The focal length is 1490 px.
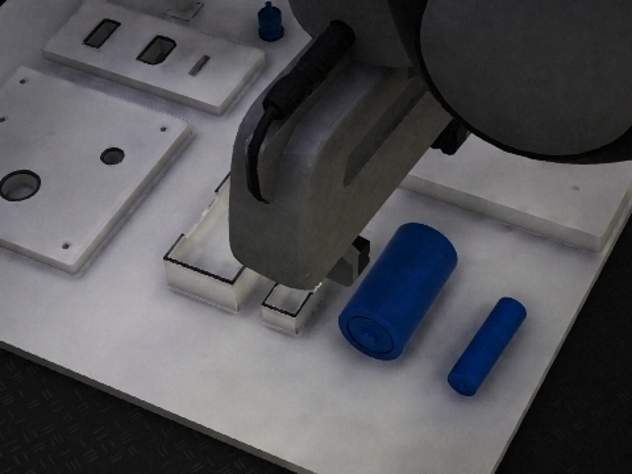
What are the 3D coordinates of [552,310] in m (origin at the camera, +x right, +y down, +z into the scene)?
(0.109, 0.034, 0.689)

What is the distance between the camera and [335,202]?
54.6 centimetres

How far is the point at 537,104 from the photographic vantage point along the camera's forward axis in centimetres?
39.3

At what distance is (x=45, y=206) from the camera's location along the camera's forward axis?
2.431ft

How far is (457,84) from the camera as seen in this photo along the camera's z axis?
1.321 feet

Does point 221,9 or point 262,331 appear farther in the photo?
point 221,9

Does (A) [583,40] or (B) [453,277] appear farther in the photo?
(B) [453,277]

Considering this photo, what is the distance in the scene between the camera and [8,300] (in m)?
0.71

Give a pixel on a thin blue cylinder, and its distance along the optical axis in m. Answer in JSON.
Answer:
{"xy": [487, 349], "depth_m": 0.658}

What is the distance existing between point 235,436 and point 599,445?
0.519 feet

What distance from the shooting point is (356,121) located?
20.92 inches

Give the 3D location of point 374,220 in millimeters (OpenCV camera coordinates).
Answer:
(29, -8, 733)

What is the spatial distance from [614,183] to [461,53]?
0.34m

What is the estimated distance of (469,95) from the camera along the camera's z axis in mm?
403

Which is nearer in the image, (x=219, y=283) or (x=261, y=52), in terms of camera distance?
(x=219, y=283)

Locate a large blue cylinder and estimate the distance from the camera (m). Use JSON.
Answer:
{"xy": [404, 283], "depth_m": 0.663}

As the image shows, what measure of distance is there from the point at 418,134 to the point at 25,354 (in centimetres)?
22.4

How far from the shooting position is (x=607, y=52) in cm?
37.7

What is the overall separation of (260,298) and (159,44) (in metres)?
0.19
